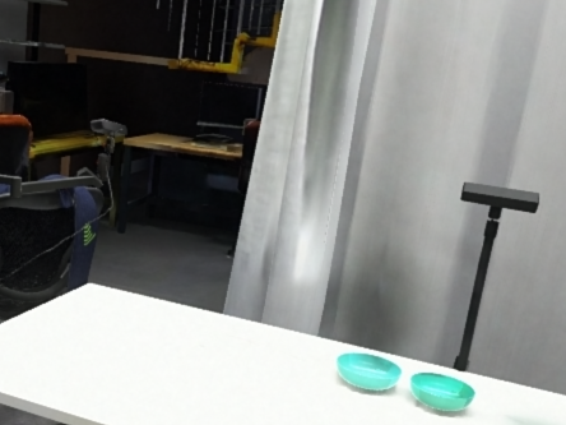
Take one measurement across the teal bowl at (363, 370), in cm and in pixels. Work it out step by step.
Actual size ≈ 14.1 cm
Opposite edges: (336, 363), (398, 379)
Size in the image = sqrt((398 - 336)^2 + (379 - 363)^2) = 64 px
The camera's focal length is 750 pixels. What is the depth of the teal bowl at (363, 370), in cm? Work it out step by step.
Distance = focal length * actual size / size in the image = 750 * 14.1 / 64 = 165.2 cm
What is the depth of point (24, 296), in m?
2.629
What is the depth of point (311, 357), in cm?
185.6
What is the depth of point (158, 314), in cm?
204.5
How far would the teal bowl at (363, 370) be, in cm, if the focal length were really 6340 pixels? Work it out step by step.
Distance = focal length * actual size / size in the image = 6340 * 14.1 / 64 = 1396.8 cm
